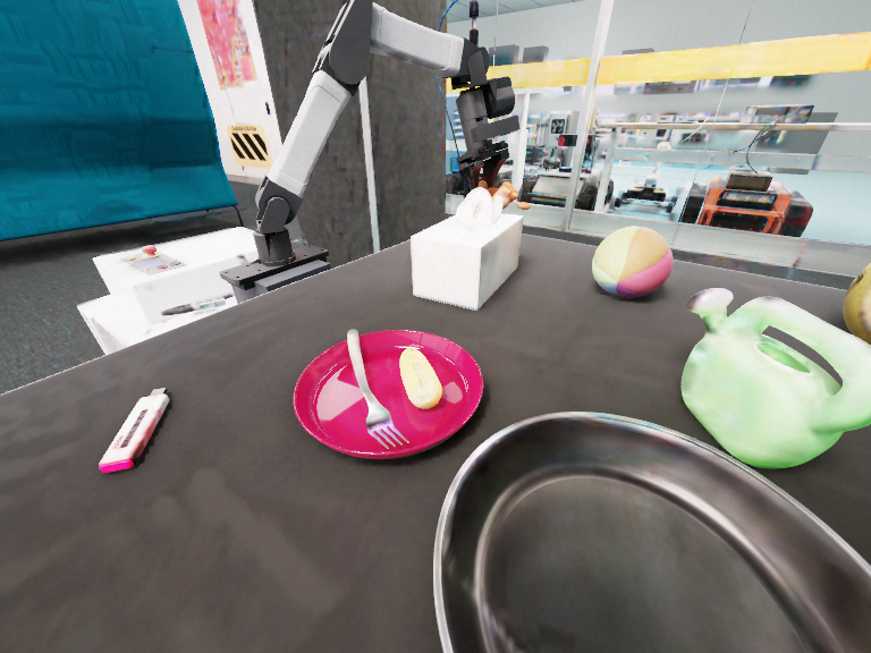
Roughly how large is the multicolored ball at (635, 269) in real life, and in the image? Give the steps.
Actual size ~ 10.6 cm
Edges: (616, 231), (647, 293)
Apparent size = sqrt((647 - 616)**2 + (293 - 231)**2) = 69 px
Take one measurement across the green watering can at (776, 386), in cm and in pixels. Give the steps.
Actual size ~ 13.4 cm
Edges: (772, 469), (782, 299)
Apparent size = sqrt((782 - 772)**2 + (469 - 299)**2) = 170 px
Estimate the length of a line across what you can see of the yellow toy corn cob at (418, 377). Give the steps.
Actual size ~ 3.3 cm
Edges: (403, 385), (433, 370)
Apparent size = sqrt((433 - 403)**2 + (385 - 370)**2) = 34 px
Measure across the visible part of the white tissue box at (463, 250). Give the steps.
Actual size ~ 14.9 cm
Edges: (435, 224), (501, 285)
Apparent size = sqrt((501 - 435)**2 + (285 - 224)**2) = 90 px
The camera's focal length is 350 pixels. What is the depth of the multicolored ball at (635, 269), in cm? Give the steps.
Depth = focal length * actual size / apparent size = 350 * 10.6 / 69 = 53.8 cm
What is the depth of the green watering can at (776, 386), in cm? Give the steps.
Depth = focal length * actual size / apparent size = 350 * 13.4 / 170 = 27.6 cm
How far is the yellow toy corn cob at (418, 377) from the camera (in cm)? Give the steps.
Depth = focal length * actual size / apparent size = 350 * 3.3 / 34 = 34.0 cm
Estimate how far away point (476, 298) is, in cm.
51.3
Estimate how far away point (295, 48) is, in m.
1.485
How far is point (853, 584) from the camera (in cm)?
18.9
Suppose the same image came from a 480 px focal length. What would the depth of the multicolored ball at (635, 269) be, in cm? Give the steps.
Depth = focal length * actual size / apparent size = 480 * 10.6 / 69 = 73.7 cm
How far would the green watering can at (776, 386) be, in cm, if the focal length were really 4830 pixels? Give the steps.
Depth = focal length * actual size / apparent size = 4830 * 13.4 / 170 = 380.7 cm
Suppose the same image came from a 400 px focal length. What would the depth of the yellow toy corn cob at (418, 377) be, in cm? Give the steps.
Depth = focal length * actual size / apparent size = 400 * 3.3 / 34 = 38.8 cm
